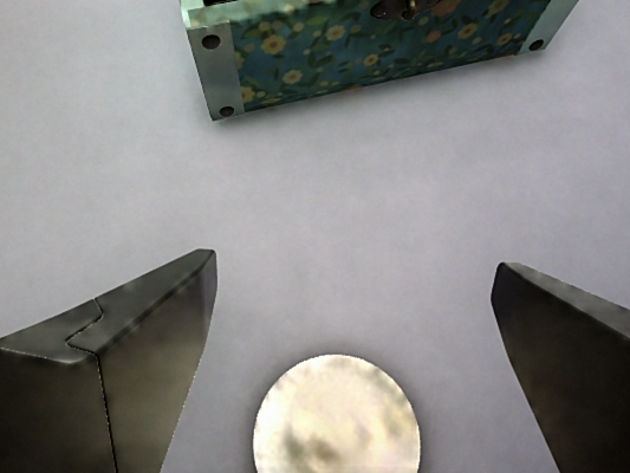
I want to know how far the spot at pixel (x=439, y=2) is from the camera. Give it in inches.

7.3

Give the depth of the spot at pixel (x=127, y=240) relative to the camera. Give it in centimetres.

19.5

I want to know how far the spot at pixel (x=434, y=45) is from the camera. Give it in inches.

8.2

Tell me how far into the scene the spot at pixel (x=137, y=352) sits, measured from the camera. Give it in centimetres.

6.9

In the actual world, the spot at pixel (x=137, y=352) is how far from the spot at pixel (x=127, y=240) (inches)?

5.4

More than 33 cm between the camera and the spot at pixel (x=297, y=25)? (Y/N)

N

